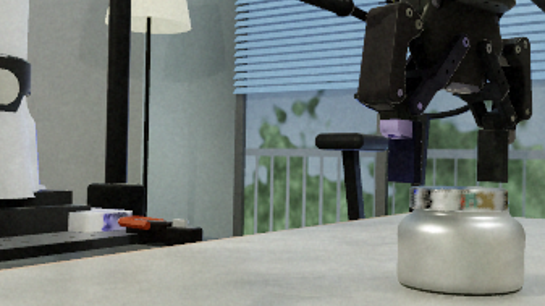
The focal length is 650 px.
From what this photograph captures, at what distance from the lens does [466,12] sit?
40.6 centimetres

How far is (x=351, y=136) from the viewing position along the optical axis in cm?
204.8

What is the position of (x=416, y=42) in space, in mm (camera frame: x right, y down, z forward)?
(91, -69, 402)

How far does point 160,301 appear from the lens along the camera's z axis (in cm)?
36.3

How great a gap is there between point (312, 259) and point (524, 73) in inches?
8.56

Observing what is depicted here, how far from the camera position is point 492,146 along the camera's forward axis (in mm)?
441

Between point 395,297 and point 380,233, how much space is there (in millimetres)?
349

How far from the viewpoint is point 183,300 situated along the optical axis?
36.7 centimetres

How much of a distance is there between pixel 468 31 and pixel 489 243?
5.38 inches

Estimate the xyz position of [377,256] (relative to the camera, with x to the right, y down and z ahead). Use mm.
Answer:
(89, 87, 542)

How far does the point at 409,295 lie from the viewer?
38.0cm

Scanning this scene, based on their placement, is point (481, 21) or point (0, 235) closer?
point (481, 21)

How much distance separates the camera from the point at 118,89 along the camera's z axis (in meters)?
0.915

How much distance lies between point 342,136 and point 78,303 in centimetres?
174.6

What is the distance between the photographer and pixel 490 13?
41.8 centimetres

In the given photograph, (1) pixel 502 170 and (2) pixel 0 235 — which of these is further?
(2) pixel 0 235
